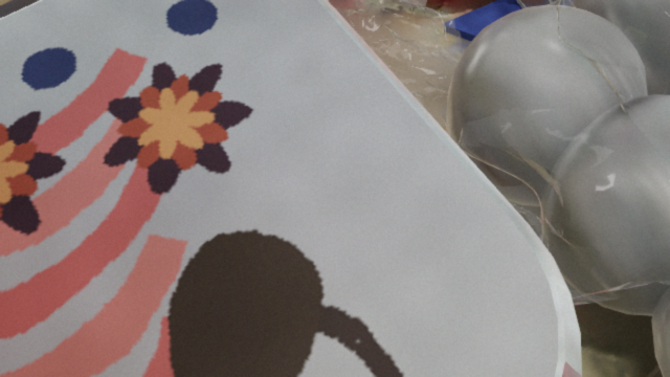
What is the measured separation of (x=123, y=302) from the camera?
0.120 m

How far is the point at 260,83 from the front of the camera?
147 millimetres

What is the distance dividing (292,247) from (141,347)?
0.027 metres

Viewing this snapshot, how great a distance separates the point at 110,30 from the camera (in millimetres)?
158

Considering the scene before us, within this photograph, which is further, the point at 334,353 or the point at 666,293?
the point at 666,293

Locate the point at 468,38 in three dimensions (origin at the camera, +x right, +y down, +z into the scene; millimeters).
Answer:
(56, -63, 338)

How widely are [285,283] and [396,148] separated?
0.104 ft

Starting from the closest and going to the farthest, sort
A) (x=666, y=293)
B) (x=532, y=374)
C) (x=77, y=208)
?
(x=532, y=374) < (x=77, y=208) < (x=666, y=293)

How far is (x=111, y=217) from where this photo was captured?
0.425ft

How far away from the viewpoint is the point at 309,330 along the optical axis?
116 mm

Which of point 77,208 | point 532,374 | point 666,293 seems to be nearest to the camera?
point 532,374

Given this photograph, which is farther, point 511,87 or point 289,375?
point 511,87

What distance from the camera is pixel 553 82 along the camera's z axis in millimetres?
236

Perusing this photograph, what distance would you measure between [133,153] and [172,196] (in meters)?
0.012

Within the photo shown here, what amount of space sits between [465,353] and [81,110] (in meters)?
0.081

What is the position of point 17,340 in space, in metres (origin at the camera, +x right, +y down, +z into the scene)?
(-0.046, 0.022, 0.117)

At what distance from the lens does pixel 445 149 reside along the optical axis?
0.444 feet

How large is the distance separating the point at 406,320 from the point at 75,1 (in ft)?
0.322

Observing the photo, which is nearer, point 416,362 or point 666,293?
point 416,362

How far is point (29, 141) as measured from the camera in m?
0.141

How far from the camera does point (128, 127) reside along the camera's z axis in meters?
0.142

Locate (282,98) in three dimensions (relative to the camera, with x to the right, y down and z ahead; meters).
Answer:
(-0.010, -0.016, 0.144)
